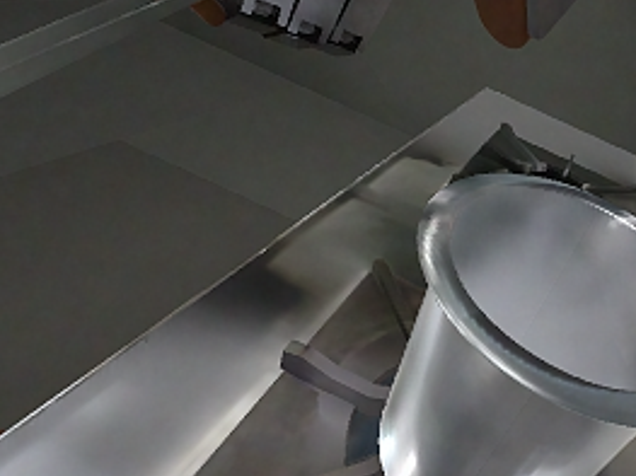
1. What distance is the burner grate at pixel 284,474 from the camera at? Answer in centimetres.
37.9
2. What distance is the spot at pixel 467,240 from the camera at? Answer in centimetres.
33.6
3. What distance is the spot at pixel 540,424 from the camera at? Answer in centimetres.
20.0
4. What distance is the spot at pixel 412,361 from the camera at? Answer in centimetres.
29.8
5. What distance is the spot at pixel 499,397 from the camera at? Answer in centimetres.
21.1
